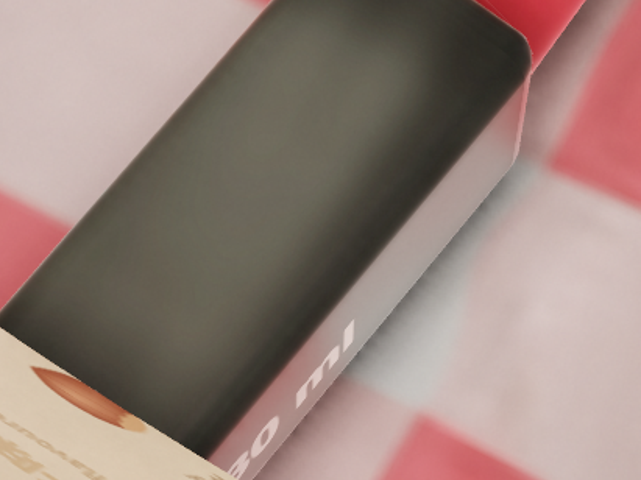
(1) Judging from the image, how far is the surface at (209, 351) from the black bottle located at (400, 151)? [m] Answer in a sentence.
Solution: The real-world distance between the surface at (209, 351) and the black bottle located at (400, 151) is approximately 0.036 m.
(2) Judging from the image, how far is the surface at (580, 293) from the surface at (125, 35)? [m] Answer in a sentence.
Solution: The real-world distance between the surface at (580, 293) and the surface at (125, 35) is approximately 0.073 m.
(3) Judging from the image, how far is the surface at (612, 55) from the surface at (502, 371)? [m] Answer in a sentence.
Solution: The real-world distance between the surface at (612, 55) and the surface at (502, 371) is approximately 0.049 m.
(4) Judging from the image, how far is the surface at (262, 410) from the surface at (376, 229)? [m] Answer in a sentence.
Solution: The real-world distance between the surface at (262, 410) and the surface at (376, 229) is approximately 0.027 m.
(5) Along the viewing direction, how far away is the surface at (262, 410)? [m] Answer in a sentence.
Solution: The surface at (262, 410) has a depth from the camera of 0.424 m.
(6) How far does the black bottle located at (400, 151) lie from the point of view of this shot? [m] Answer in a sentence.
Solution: Relative to the camera, the black bottle located at (400, 151) sits at a depth of 0.426 m.
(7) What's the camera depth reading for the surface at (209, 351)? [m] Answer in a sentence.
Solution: The surface at (209, 351) sits 0.416 m from the camera.
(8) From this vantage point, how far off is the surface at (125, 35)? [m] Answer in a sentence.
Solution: The surface at (125, 35) is at a depth of 0.472 m.
